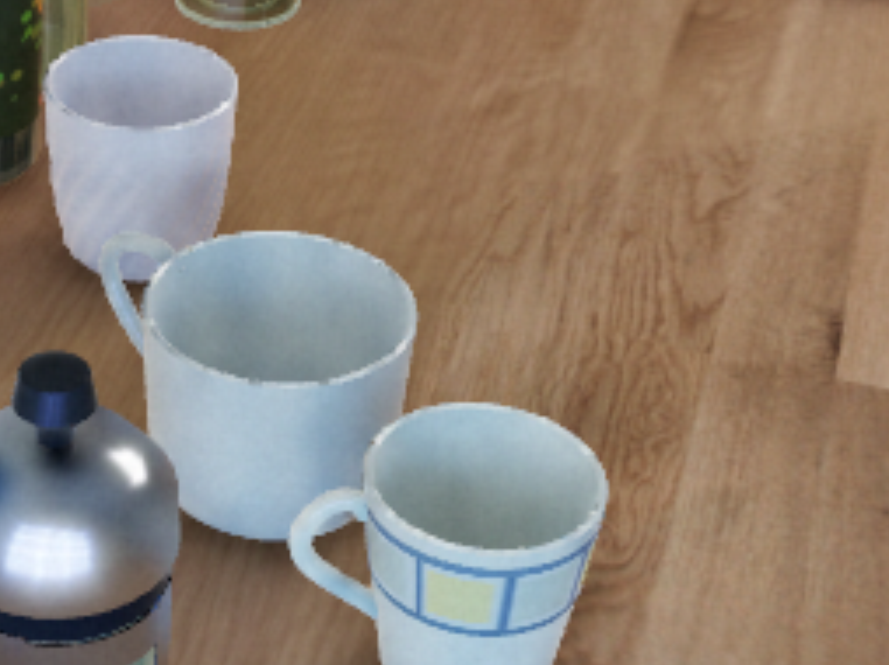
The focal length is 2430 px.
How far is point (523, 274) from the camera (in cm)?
104.1
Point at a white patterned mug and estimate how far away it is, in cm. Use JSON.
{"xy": [512, 484], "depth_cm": 82.8}
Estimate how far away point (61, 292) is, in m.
1.026
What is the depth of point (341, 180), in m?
1.105
